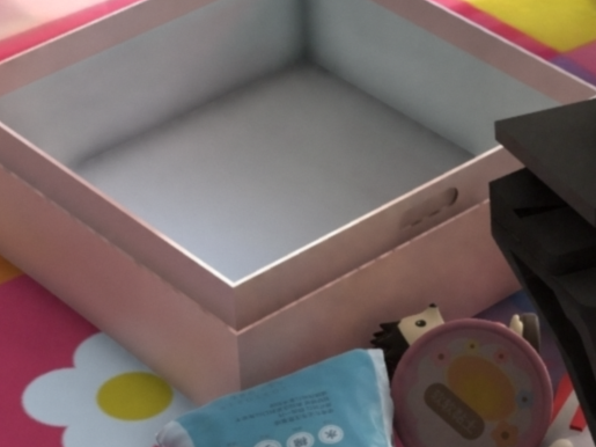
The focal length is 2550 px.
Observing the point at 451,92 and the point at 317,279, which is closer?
the point at 317,279

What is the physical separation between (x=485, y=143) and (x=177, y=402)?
199 mm

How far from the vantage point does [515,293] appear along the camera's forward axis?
3.330 feet

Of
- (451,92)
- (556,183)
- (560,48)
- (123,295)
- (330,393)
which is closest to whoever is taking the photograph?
(556,183)

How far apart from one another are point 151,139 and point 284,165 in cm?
6.3

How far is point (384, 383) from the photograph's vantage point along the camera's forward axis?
90.8 cm

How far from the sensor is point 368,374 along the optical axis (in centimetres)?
91.0

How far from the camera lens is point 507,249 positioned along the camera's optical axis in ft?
2.427

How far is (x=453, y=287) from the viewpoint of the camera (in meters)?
0.988

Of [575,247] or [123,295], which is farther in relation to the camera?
[123,295]

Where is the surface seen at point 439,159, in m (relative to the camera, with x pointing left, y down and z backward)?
(-0.061, -0.028, -1.091)

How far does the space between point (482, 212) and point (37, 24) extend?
1.112 ft

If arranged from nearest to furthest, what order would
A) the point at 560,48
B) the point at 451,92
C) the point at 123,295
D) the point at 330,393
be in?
the point at 330,393, the point at 123,295, the point at 451,92, the point at 560,48

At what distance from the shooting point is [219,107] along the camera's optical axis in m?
1.134

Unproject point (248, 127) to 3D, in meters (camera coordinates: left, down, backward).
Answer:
(0.022, -0.042, -1.119)

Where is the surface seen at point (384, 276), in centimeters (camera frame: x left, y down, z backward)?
(-3.3, 2.0, -95.8)

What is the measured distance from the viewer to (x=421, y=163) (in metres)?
1.089

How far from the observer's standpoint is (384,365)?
3.035 ft

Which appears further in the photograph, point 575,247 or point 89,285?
point 89,285

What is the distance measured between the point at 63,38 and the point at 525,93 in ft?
0.637

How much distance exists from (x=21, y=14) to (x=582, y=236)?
1.912ft

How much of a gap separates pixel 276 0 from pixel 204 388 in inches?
9.67

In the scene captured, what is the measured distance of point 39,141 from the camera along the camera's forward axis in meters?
1.081
